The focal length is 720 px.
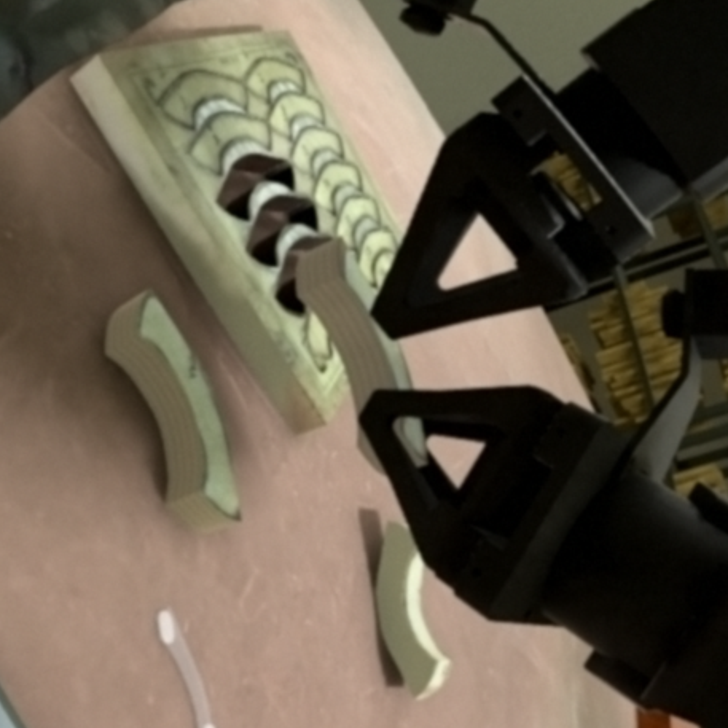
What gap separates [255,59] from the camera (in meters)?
0.43

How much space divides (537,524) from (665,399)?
6.3 cm

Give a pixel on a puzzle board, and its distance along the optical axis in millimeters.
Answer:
(180,147), 326 millimeters

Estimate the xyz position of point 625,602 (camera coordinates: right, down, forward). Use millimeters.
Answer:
(74, 66, 186)

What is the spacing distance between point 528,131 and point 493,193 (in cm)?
2.5

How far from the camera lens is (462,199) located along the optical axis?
0.956 feet

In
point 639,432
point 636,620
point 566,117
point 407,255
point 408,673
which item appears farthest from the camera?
point 408,673

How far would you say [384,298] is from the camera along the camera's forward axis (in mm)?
267

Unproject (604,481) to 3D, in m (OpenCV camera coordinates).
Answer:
(0.072, 0.034, 0.205)

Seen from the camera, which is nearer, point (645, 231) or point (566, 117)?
point (645, 231)

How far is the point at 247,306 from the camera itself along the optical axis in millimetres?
333

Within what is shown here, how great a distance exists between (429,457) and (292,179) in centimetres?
21.3

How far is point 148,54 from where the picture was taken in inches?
12.92

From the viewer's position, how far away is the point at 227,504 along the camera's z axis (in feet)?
0.88

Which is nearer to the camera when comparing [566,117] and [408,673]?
[566,117]

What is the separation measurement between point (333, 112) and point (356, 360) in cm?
29.2

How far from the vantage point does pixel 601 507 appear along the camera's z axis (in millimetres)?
201

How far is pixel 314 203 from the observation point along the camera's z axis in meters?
0.43
